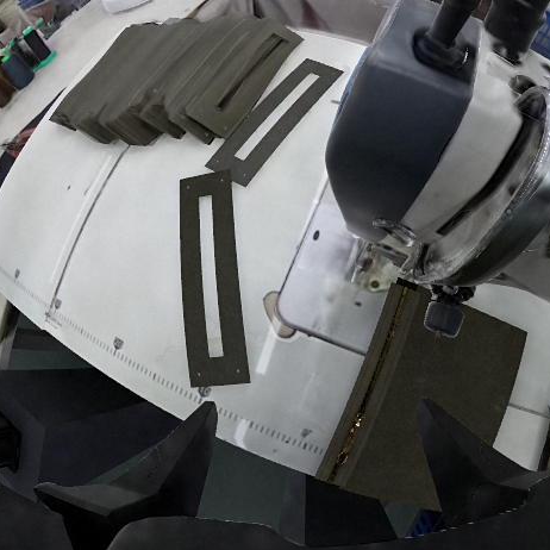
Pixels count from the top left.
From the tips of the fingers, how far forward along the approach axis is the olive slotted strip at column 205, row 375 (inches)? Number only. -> 4.4
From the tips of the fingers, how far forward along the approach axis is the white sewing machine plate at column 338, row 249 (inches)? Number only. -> 6.8
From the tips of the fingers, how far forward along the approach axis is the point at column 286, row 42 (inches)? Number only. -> 13.1
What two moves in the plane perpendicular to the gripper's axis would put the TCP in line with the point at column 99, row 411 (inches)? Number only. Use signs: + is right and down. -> -12.0, 8.5
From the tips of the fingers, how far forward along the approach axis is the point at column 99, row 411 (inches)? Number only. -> 6.8
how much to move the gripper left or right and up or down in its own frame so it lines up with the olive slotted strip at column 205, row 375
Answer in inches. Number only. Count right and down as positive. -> -3.6, 2.9
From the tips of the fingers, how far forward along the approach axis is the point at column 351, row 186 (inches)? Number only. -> 0.9
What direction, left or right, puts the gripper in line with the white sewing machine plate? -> right
